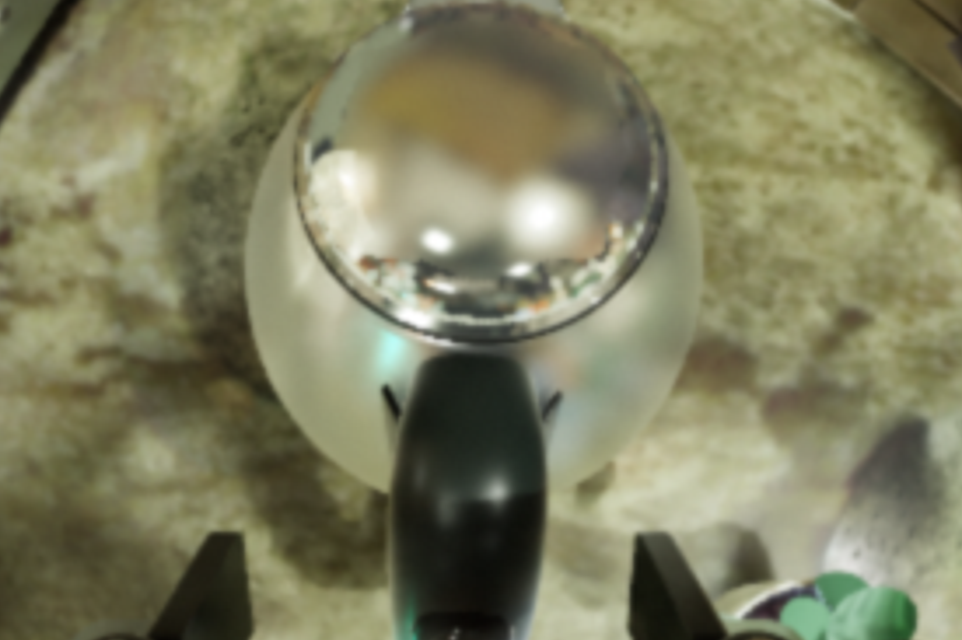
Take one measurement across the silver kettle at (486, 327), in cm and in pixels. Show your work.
Physical size ≈ 12.2 cm
Opposite edges: (252, 209), (653, 412)
Apparent size = √((653 − 252)² + (412 − 209)²) = 449 px
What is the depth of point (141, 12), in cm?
40.4
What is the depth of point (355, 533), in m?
0.383
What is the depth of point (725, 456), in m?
0.383
